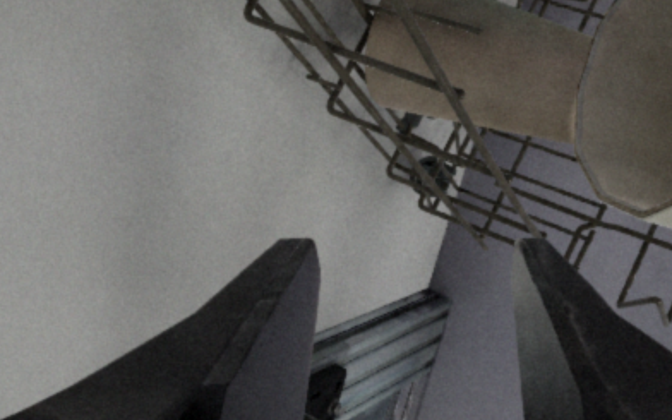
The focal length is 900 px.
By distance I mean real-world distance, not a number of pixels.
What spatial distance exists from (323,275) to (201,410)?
621 mm

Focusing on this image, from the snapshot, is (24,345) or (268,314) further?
(24,345)

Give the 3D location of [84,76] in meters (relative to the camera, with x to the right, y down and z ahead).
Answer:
(-0.119, -0.064, 0.438)

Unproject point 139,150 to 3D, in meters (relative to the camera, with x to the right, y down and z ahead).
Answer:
(-0.104, -0.032, 0.488)

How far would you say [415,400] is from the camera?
39.49 inches

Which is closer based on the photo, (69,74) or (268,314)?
(268,314)

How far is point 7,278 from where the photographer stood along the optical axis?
448 millimetres

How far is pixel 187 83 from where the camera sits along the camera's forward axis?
0.50m

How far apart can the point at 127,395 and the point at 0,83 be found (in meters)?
0.35

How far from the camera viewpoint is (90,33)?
1.413 ft

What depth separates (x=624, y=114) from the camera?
28.2 cm

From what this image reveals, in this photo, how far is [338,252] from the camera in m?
0.71

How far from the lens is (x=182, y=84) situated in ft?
1.62

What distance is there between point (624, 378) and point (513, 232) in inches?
33.07

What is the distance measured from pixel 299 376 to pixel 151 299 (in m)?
0.42

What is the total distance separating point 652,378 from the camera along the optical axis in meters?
0.09

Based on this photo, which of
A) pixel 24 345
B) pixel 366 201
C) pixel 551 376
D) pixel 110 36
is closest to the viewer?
pixel 551 376
